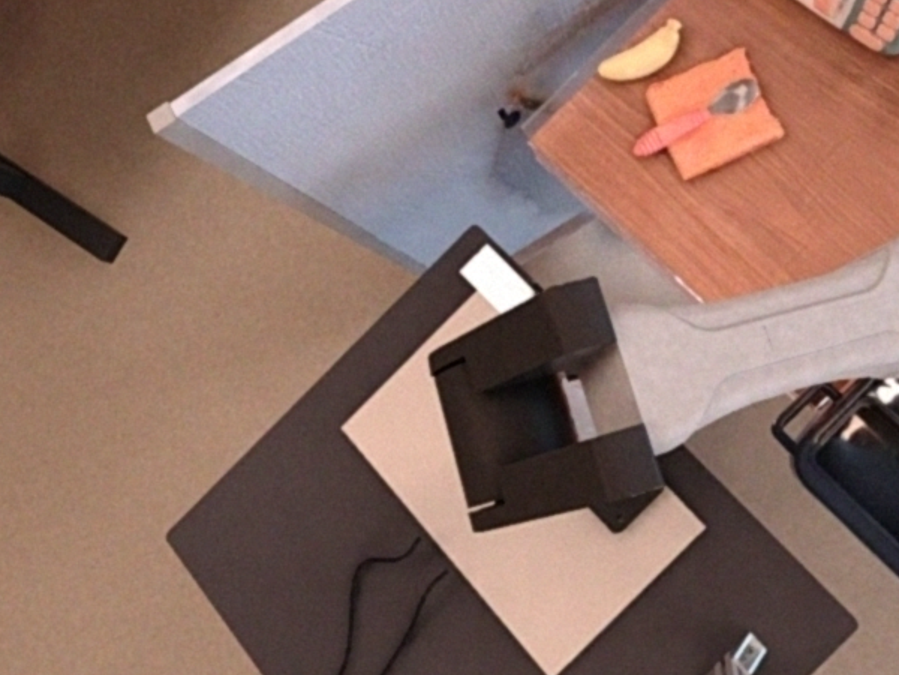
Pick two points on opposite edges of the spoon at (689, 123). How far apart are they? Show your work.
Actual size: about 13.7 cm
Opposite edges: (636, 155), (757, 84)
Apparent size = sqrt((757 - 636)^2 + (155 - 84)^2) = 140 px
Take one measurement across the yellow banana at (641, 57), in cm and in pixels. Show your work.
Actual size: about 8.2 cm
Opposite edges: (608, 79), (678, 35)
Apparent size = sqrt((678 - 608)^2 + (79 - 35)^2) = 83 px
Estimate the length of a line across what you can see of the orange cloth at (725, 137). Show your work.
Actual size: about 10.5 cm
Opposite edges: (675, 165), (770, 113)
Apparent size = sqrt((770 - 675)^2 + (165 - 113)^2) = 108 px
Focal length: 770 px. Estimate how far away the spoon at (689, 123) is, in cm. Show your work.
Depth = focal length * actual size / apparent size = 770 * 13.7 / 140 = 75.3 cm
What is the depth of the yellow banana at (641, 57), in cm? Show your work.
Depth = focal length * actual size / apparent size = 770 * 8.2 / 83 = 76.1 cm
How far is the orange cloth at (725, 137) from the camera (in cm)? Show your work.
Depth = focal length * actual size / apparent size = 770 * 10.5 / 108 = 74.9 cm
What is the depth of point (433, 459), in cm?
77.7
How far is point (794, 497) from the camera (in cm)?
136.6
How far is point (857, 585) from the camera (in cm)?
132.1
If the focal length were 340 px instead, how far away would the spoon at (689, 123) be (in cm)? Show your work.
Depth = focal length * actual size / apparent size = 340 * 13.7 / 140 = 33.3 cm
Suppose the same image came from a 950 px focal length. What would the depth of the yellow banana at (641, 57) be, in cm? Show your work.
Depth = focal length * actual size / apparent size = 950 * 8.2 / 83 = 93.9 cm
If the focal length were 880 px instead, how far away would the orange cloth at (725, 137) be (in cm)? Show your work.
Depth = focal length * actual size / apparent size = 880 * 10.5 / 108 = 85.6 cm
